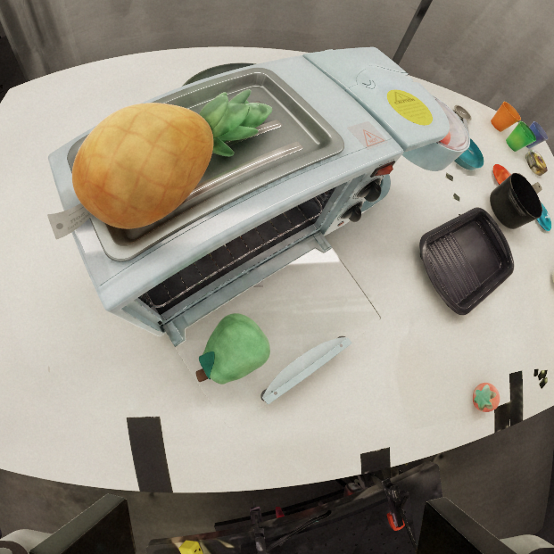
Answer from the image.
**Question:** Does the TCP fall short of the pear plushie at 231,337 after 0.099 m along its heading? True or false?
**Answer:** true

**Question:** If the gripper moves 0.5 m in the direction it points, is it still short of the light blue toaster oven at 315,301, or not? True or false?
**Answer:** false

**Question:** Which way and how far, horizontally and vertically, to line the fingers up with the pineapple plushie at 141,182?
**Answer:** Go 0.080 m to the left and 0.150 m up.

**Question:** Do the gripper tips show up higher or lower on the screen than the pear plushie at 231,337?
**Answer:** The gripper tips are lower in the frame.

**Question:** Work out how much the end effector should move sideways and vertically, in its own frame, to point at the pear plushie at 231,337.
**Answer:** To center the pear plushie at 231,337 on the tool axis, the gripper moves 0.049 m to the left and 0.071 m up.

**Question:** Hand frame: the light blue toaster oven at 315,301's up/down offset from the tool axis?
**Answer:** I'd say 0.121 m up.

